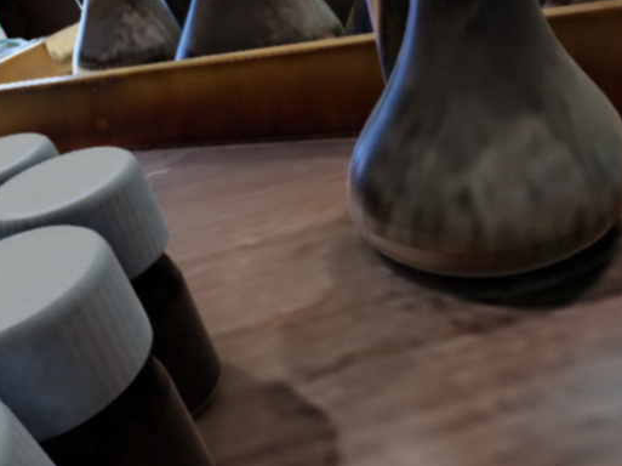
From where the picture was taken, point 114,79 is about twenty-four centimetres away.
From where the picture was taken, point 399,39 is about fifteen centimetres away.
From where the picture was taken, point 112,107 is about twenty-five centimetres away.
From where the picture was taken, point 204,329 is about twelve centimetres away.
